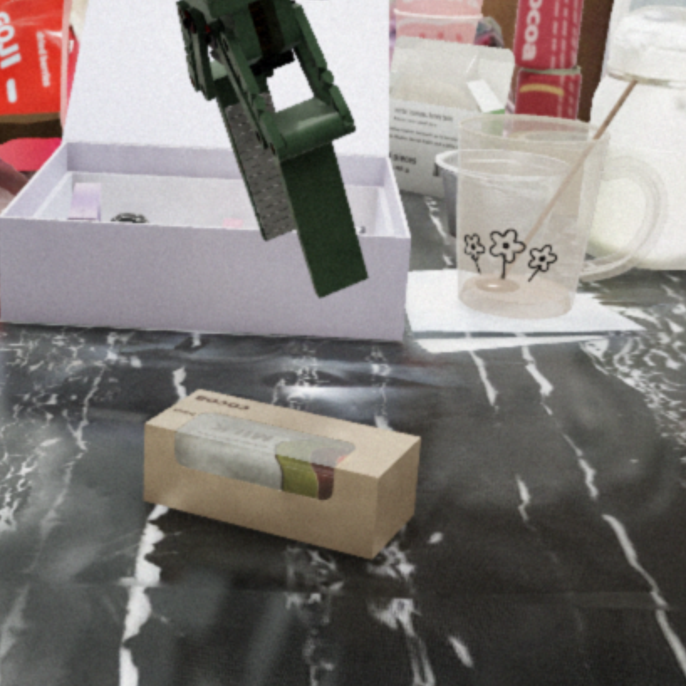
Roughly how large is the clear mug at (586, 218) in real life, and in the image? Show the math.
Physical size ≈ 11.7 cm
Edges: (456, 215), (665, 220)
Size in the image = sqrt((665 - 456)^2 + (220 - 215)^2) = 209 px
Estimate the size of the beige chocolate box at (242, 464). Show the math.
Physical size ≈ 11.0 cm
Edges: (144, 443), (414, 502)
Size in the image = sqrt((414 - 144)^2 + (502 - 443)^2) = 276 px
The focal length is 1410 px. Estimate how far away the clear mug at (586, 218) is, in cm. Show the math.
Depth = focal length * physical size / size in the image = 1410 * 11.7 / 209 = 78.9 cm
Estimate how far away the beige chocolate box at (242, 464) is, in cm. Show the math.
Depth = focal length * physical size / size in the image = 1410 * 11.0 / 276 = 56.2 cm
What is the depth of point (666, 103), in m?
0.911
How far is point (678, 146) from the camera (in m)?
0.916
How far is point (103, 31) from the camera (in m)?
1.034
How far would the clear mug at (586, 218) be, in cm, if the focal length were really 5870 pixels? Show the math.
Depth = focal length * physical size / size in the image = 5870 * 11.7 / 209 = 328.6 cm
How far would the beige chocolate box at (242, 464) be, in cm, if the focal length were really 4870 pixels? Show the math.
Depth = focal length * physical size / size in the image = 4870 * 11.0 / 276 = 194.1 cm
